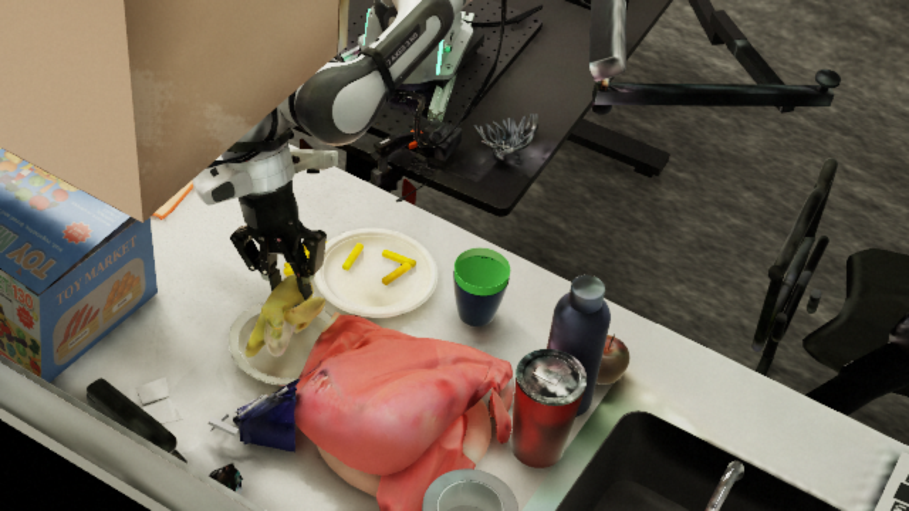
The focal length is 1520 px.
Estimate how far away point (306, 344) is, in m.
2.099
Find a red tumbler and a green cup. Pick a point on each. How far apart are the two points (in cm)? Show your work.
Red tumbler: pixel (551, 412), depth: about 188.8 cm
Green cup: pixel (475, 271), depth: about 215.3 cm
Offset across the image: about 19.5 cm
Depth offset = 215.3 - 188.8 = 26.5 cm
Distance = sqrt(offset across the image^2 + depth offset^2) = sqrt(19.5^2 + 26.5^2) = 32.9 cm
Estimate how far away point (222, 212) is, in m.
2.270
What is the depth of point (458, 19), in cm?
269.9
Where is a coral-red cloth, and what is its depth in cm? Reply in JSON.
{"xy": [401, 386], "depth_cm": 190.4}
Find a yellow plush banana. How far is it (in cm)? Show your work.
Location: (277, 327)
Edges: (247, 356), (302, 294)
Size in pixels = sqrt((302 - 247)^2 + (356 - 294)^2) = 83 px
True size: about 11.2 cm
Distance = focal length * true size / size in pixels = 1520 * 11.2 / 83 = 205.1 cm
